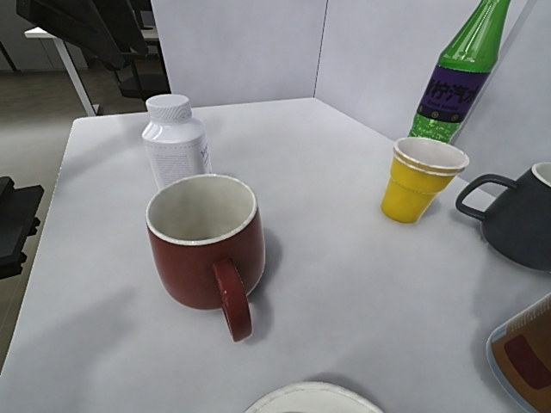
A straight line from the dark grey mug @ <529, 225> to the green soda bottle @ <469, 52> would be 19.5 cm long.
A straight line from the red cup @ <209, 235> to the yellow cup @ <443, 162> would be 28.4 cm long.
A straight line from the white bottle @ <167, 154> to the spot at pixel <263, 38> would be 51.3 cm long.
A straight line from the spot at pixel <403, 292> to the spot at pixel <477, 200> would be 22.7 cm long.
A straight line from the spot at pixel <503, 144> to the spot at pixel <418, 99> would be 15.3 cm long.
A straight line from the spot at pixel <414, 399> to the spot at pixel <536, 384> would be 6.8 cm long.
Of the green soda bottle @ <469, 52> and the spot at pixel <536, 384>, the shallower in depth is the spot at pixel <536, 384>.
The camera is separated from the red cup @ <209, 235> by 25.4 cm.
